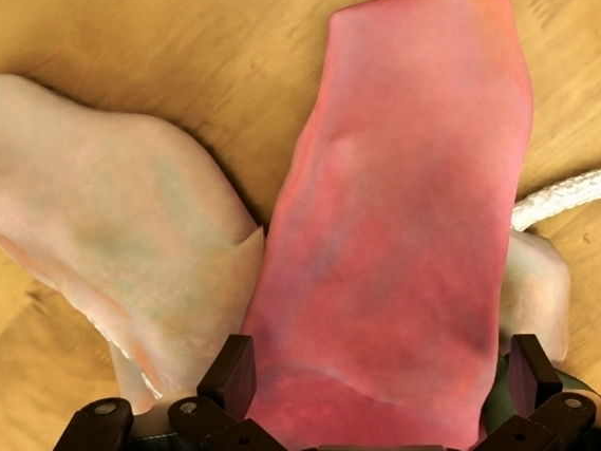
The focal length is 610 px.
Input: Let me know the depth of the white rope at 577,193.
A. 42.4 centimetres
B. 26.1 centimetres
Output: B.
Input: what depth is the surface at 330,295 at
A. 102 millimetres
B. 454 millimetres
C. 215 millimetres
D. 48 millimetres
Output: C.
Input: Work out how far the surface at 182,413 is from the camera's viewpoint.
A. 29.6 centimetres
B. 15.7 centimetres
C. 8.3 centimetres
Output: B.
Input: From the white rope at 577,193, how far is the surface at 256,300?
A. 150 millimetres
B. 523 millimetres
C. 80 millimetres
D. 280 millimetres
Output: A.
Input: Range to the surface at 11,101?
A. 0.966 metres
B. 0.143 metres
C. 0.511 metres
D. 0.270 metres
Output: D.
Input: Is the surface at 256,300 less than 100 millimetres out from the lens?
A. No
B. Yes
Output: A.
